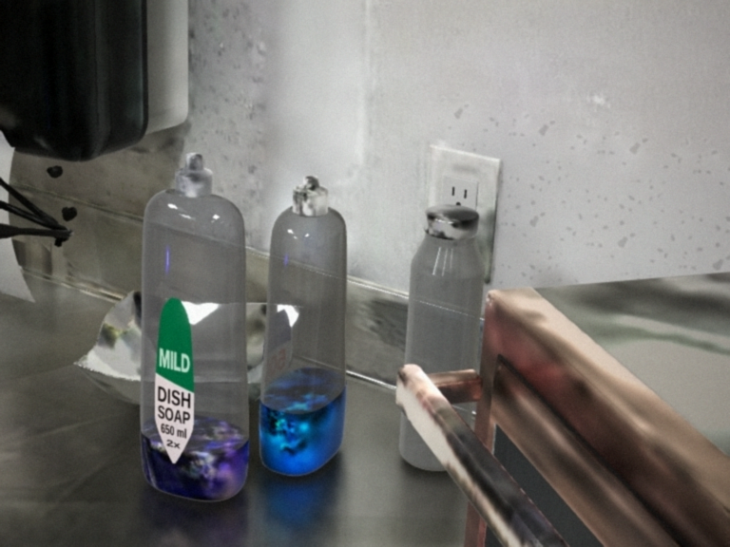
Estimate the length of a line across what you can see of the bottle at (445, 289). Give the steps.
Real size ≈ 5.9 cm
Edges: (409, 287), (482, 292)
Size in the image = √((482 − 409)² + (292 − 287)²) = 73 px
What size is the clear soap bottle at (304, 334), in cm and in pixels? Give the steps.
Real size ≈ 21.9 cm
Edges: (301, 475), (307, 215)
Size in the image = √((307 − 301)² + (475 − 215)²) = 260 px
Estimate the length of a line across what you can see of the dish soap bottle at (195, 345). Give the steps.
Real size ≈ 8.2 cm
Edges: (141, 345), (247, 345)
Size in the image = 247 − 141 = 106 px
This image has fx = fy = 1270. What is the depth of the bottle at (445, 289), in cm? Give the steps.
Depth = focal length × real size ÷ size in the image = 1270 × 5.9 ÷ 73 = 102.6 cm
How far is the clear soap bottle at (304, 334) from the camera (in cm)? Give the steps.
Depth = focal length × real size ÷ size in the image = 1270 × 21.9 ÷ 260 = 107.0 cm
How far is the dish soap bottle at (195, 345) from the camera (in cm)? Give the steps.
Depth = focal length × real size ÷ size in the image = 1270 × 8.2 ÷ 106 = 98.2 cm
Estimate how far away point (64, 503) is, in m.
0.995
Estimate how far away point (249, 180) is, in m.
1.240
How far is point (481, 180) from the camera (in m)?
1.093
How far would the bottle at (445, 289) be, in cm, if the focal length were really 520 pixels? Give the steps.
Depth = focal length × real size ÷ size in the image = 520 × 5.9 ÷ 73 = 42.0 cm
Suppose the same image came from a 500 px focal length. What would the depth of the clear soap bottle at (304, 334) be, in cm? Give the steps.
Depth = focal length × real size ÷ size in the image = 500 × 21.9 ÷ 260 = 42.1 cm
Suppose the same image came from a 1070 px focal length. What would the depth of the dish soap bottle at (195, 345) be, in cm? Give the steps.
Depth = focal length × real size ÷ size in the image = 1070 × 8.2 ÷ 106 = 82.8 cm
